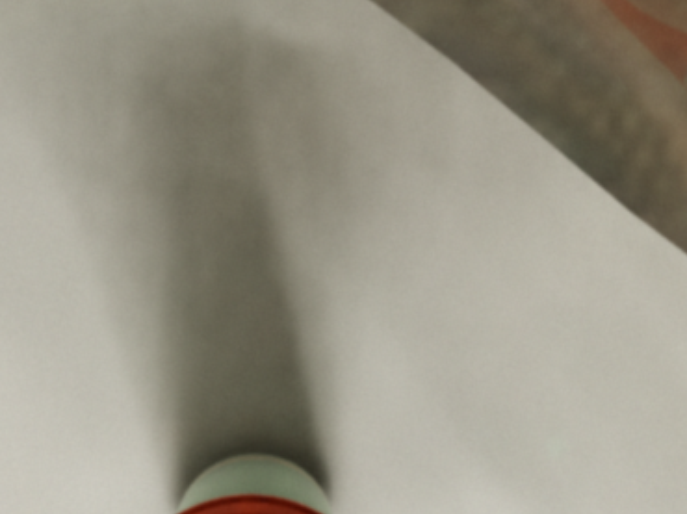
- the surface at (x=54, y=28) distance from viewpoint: 232 mm
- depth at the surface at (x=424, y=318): 246 mm
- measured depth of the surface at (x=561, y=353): 249 mm
